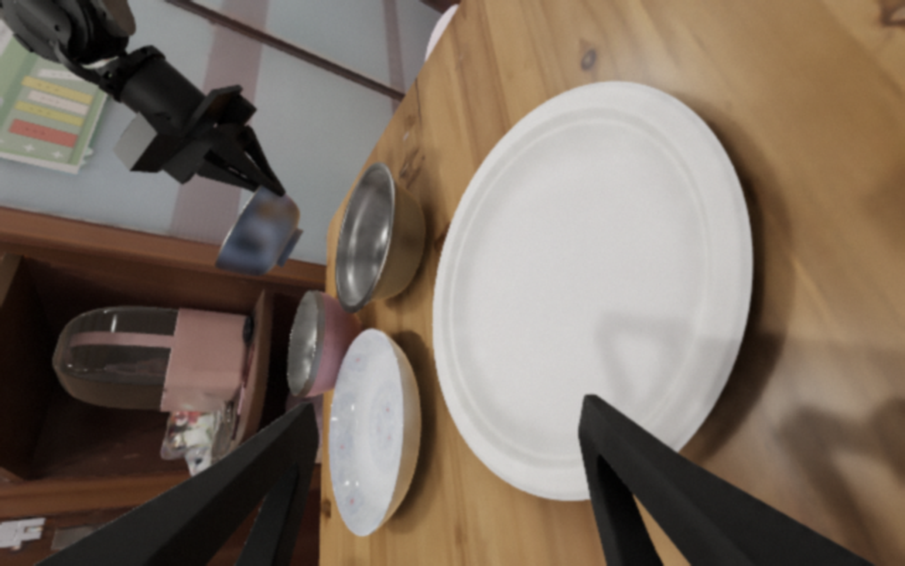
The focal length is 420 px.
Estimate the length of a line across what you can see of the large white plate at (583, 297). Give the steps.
Real span ≈ 21.2 cm
Edge pixels: (526, 492), (660, 90)
Span in pixels = √((660 - 526)² + (492 - 90)²) = 424 px
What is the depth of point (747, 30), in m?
0.189
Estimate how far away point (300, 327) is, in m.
0.556
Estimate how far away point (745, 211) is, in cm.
16.0
